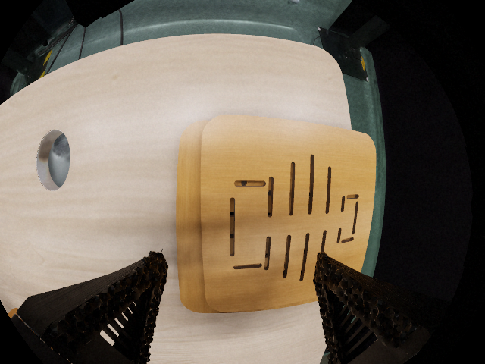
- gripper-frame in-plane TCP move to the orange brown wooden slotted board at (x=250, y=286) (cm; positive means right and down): [0.7, 3.5]
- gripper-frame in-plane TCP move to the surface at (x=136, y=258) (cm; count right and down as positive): [-7.4, 1.4]
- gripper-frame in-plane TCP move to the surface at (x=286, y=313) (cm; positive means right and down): [4.1, 8.3]
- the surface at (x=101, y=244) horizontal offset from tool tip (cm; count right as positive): -10.3
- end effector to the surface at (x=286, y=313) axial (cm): 1.6
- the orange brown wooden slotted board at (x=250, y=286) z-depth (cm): 11.8
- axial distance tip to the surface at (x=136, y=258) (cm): 1.3
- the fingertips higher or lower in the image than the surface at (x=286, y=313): higher
